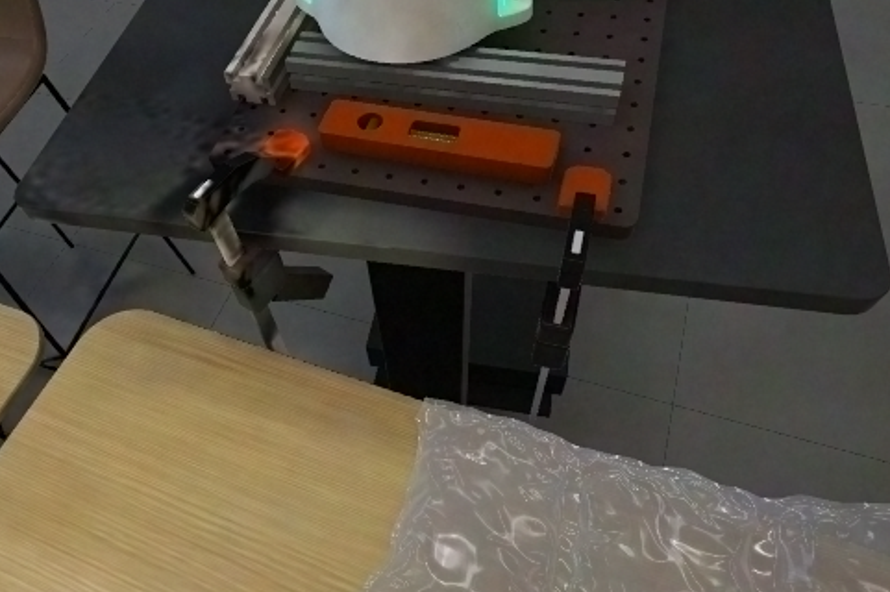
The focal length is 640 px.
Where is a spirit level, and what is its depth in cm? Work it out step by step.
Position in the image: (359, 119)
Opposite edges: (320, 124), (556, 159)
Span in the image = sqrt((556 - 320)**2 + (159 - 124)**2) = 239 px
Actual span ~ 16.5 cm
Distance from the camera = focal length * actual span / span in the image = 640 * 16.5 / 239 = 44.2 cm
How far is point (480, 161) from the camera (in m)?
0.428
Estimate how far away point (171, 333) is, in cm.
56.8
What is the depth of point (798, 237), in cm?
39.9
